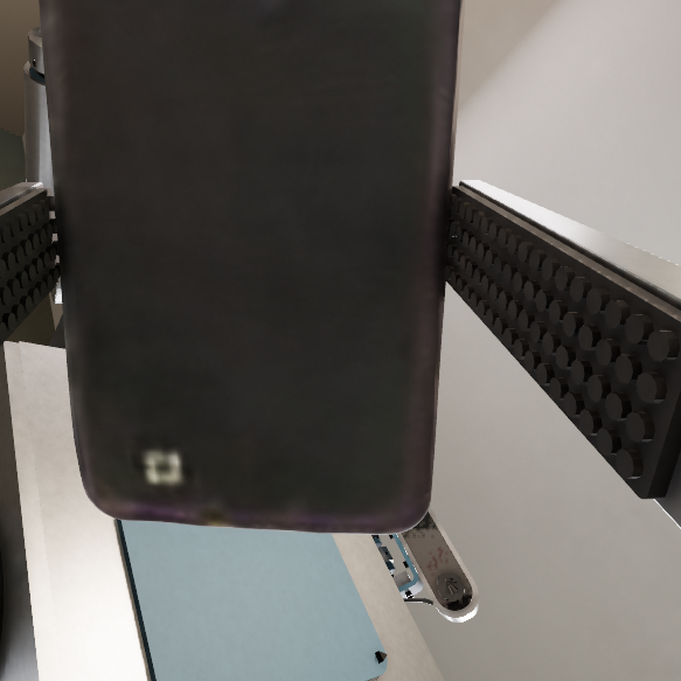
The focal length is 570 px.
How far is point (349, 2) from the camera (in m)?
0.108
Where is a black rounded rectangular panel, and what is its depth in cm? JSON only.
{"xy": [210, 227], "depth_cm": 11.8}
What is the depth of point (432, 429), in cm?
13.0
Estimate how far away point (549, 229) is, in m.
0.084
